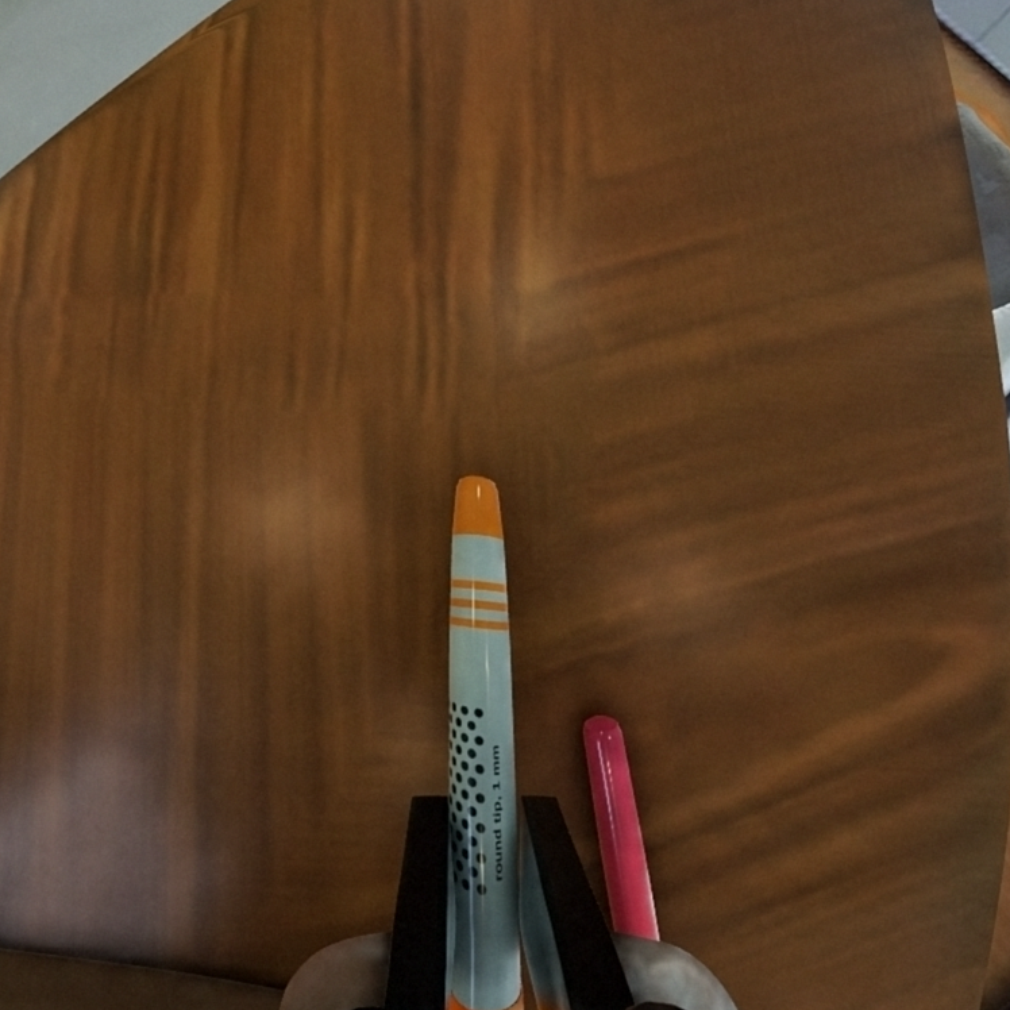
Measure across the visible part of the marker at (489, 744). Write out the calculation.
Real size ~ 1.1 cm
Endpoints: (449, 745), (512, 744)
Size in pixels = sqrt((512 - 449)**2 + (745 - 744)**2) = 63 px
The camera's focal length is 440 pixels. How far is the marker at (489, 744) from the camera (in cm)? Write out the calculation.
Depth = focal length * real size / size in pixels = 440 * 1.1 / 63 = 7.7 cm
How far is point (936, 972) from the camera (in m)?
0.104
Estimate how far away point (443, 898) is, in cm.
6.1
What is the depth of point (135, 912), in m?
0.108
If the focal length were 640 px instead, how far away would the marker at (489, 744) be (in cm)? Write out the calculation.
Depth = focal length * real size / size in pixels = 640 * 1.1 / 63 = 11.2 cm
